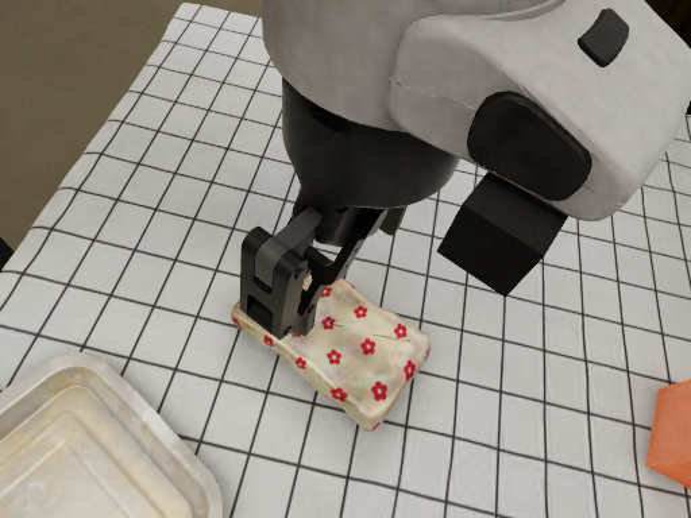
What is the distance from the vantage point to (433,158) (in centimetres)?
16.1

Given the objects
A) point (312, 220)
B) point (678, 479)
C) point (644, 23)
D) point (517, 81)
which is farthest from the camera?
point (678, 479)

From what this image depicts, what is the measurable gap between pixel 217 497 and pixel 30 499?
0.128 meters

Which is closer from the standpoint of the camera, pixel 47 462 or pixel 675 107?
pixel 675 107

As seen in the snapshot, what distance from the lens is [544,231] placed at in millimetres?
126

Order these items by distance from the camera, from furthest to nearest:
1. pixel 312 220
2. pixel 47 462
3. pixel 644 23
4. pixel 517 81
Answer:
pixel 47 462, pixel 312 220, pixel 644 23, pixel 517 81

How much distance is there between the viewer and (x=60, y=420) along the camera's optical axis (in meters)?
0.347

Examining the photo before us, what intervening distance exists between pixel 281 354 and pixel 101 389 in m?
0.135

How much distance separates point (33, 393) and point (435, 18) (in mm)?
376

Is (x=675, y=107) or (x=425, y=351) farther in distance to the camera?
(x=425, y=351)

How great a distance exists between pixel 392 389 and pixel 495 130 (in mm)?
266

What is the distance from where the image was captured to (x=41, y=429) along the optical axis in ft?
1.127

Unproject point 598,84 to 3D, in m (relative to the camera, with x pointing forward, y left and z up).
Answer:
(0.114, -0.061, 0.042)

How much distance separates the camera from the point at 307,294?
227 millimetres

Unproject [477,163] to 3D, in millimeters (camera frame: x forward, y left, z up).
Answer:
(131, -36, 26)

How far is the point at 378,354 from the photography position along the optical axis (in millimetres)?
369

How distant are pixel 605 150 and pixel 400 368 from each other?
0.276 meters

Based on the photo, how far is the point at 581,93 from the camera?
111 mm

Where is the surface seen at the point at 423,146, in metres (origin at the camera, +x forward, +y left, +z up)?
(0.153, -0.025, 0.036)

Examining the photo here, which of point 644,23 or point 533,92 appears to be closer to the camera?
point 533,92

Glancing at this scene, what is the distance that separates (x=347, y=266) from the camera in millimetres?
225

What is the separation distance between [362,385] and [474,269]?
9.08 inches

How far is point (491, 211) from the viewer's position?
0.128 metres
